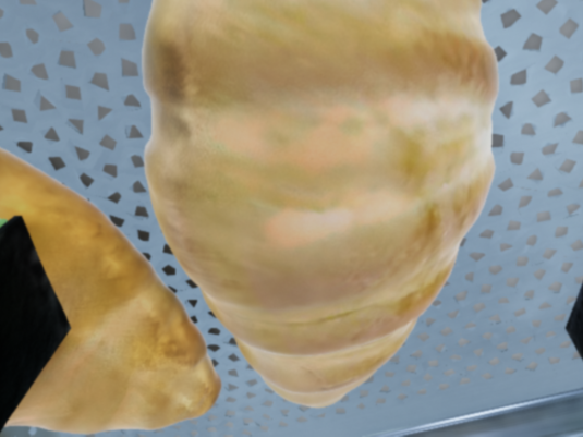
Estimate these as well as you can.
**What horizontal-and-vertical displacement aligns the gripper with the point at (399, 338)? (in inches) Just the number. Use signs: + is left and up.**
-0.7, -1.4

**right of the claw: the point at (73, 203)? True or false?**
False

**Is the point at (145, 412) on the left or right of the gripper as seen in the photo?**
left

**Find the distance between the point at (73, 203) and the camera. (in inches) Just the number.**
4.1

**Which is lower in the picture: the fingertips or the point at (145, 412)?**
The point at (145, 412)

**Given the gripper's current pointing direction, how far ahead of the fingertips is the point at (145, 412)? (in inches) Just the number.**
0.5

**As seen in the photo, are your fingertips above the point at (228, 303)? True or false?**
True

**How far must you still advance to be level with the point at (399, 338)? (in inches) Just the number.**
0.3

